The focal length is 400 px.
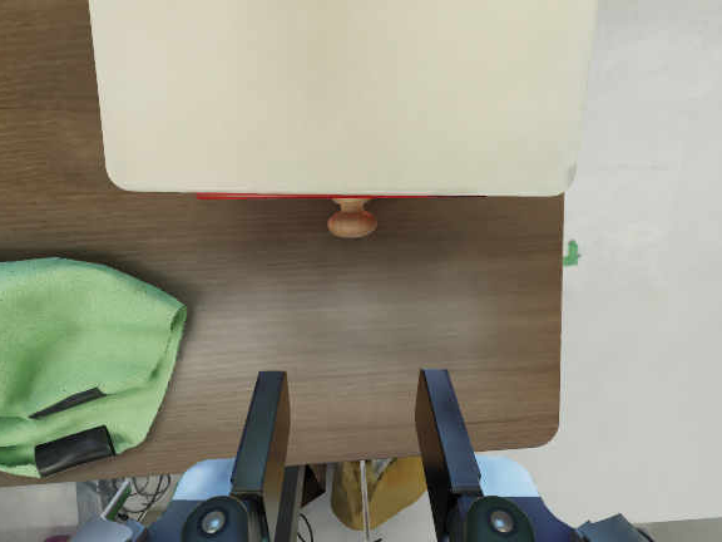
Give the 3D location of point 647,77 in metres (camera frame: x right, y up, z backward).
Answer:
(0.632, 0.428, -0.920)

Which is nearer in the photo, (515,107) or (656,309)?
(515,107)

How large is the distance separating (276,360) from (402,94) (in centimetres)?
18.2

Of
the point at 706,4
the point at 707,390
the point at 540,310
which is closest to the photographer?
the point at 540,310

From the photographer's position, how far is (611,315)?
1014 millimetres

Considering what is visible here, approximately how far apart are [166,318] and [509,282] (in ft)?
0.665

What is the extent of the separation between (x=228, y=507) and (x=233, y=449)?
209mm

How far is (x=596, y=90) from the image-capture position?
0.918 m

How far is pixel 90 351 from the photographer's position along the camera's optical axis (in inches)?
9.45

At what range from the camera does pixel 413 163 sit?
0.128 metres

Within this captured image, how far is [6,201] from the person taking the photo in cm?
22.7

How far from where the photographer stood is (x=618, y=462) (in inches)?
42.79

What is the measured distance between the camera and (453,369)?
0.852ft

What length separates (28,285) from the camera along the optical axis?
0.690 ft

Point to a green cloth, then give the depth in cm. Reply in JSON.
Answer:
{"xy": [45, 385], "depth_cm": 23.9}

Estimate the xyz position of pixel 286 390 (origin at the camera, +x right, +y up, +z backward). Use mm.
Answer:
(-21, -34, -114)

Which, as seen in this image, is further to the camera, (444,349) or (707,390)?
(707,390)

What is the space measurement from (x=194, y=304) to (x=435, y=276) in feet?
0.485
